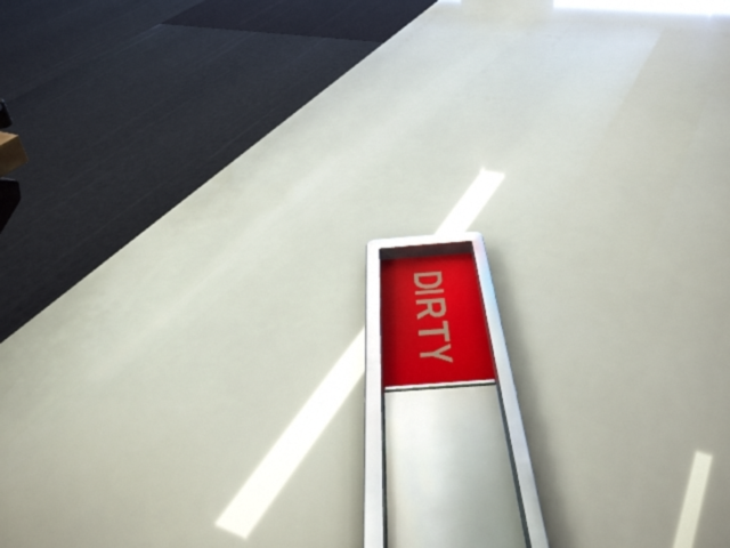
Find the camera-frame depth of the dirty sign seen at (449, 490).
219 millimeters.

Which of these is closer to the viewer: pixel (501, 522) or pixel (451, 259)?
Pixel (501, 522).

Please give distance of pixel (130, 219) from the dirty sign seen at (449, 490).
2014 millimeters.

